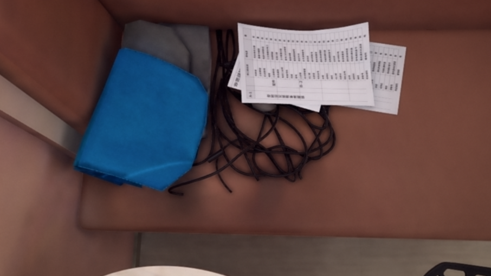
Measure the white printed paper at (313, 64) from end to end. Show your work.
True size ≈ 30.6 cm
Edges: (240, 64), (370, 64)
Size in pixels = 370 − 240 = 130 px
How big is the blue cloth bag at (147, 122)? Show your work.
True size ≈ 29.6 cm
Edges: (126, 183), (169, 63)
Size in pixels = √((169 − 126)² + (183 − 63)²) = 127 px
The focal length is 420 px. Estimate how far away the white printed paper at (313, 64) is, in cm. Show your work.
Depth = focal length × true size ÷ size in pixels = 420 × 30.6 ÷ 130 = 98.9 cm
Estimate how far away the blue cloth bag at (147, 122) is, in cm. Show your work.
Depth = focal length × true size ÷ size in pixels = 420 × 29.6 ÷ 127 = 97.9 cm
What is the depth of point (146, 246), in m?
1.439
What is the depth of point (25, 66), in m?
0.688
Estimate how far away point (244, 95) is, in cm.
96.1
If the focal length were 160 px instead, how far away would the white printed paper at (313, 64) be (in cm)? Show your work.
Depth = focal length × true size ÷ size in pixels = 160 × 30.6 ÷ 130 = 37.7 cm
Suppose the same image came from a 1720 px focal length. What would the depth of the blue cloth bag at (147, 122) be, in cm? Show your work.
Depth = focal length × true size ÷ size in pixels = 1720 × 29.6 ÷ 127 = 400.9 cm
